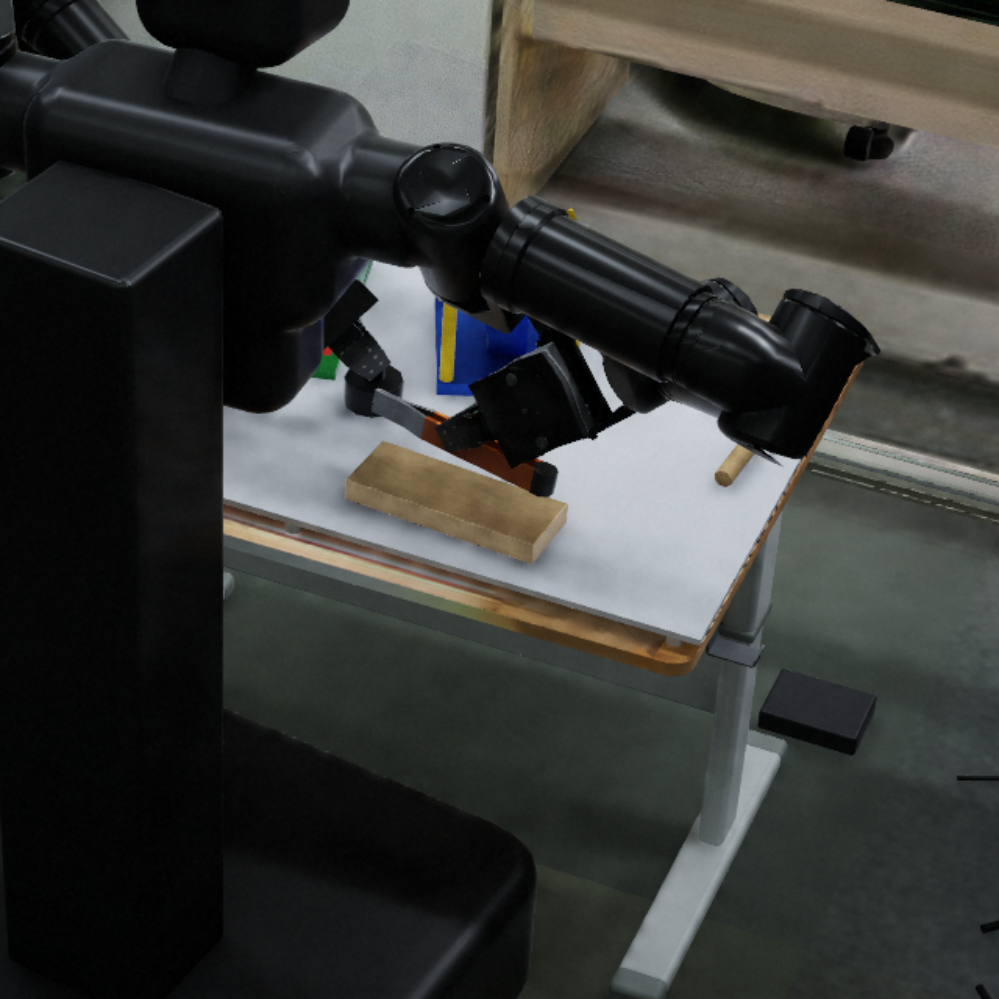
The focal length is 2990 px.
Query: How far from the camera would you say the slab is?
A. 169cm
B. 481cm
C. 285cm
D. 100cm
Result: C
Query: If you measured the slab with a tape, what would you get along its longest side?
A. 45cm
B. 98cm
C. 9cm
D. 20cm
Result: D
